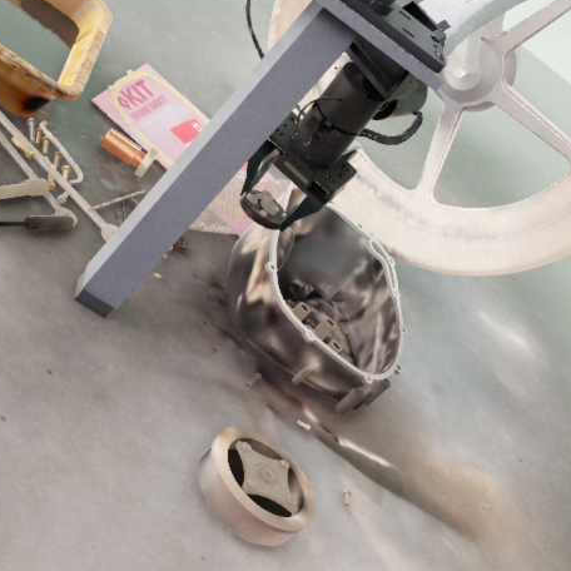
Query: How far does the spot at pixel column 102, row 218 lie from the point of view of this shot?
Result: It's roughly 4.9 feet from the lens.
Query: How big is the depth gap between the screwdriver at column 55, row 221 and the spot at pixel column 319, row 3?
Result: Roughly 0.8 feet farther from the camera.
Query: Need to know the nearer one: the spot at pixel column 334, row 281 or the spot at pixel column 296, row 137.
Result: the spot at pixel column 296, row 137
Query: camera to the round metal component at column 243, row 460 distance pls
Result: That's 4.2 feet.
Query: Let me know the depth of the spot at pixel column 375, row 347.
Result: Roughly 5.4 feet.
